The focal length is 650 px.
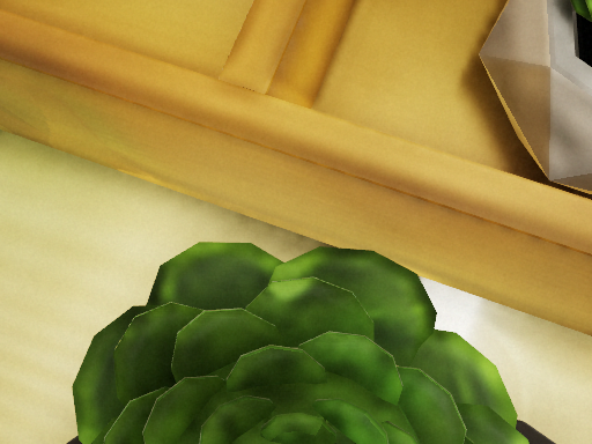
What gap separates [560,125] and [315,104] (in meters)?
0.055

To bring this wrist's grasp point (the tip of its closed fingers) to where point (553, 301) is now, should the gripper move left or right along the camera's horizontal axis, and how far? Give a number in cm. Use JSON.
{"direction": "right", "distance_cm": 4.6}

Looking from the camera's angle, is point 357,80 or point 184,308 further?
point 357,80

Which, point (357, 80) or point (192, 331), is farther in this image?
point (357, 80)

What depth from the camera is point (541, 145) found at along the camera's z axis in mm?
125

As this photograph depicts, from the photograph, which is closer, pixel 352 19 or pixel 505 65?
pixel 505 65

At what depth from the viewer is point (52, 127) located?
136mm

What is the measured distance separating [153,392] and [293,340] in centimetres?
2.0

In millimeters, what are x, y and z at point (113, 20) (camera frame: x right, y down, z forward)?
(-44, -49, 160)

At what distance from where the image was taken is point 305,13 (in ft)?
0.367

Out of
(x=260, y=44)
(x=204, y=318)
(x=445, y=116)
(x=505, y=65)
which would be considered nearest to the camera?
(x=204, y=318)

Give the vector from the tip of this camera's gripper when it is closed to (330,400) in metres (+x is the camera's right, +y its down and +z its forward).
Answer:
(0.002, -0.018, -0.033)

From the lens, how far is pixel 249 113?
10.3cm

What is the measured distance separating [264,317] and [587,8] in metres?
0.077

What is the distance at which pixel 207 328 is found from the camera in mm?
86

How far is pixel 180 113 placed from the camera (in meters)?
0.103

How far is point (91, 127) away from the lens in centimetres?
12.6

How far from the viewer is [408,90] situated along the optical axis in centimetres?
15.2

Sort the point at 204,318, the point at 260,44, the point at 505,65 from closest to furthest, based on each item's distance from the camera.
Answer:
the point at 204,318 → the point at 260,44 → the point at 505,65

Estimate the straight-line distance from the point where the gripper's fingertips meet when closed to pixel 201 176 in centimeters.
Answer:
5.5

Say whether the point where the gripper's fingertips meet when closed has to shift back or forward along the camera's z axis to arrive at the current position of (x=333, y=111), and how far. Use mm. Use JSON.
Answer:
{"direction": "forward", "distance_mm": 37}

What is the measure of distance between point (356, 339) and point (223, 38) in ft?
0.321

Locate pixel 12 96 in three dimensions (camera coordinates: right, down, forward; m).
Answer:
(-0.054, -0.024, 0.125)

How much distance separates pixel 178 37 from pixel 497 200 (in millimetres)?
93

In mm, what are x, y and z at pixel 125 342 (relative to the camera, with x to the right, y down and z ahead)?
(-23, 16, 89)

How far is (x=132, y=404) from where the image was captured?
0.085 meters

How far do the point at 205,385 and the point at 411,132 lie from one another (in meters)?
0.086
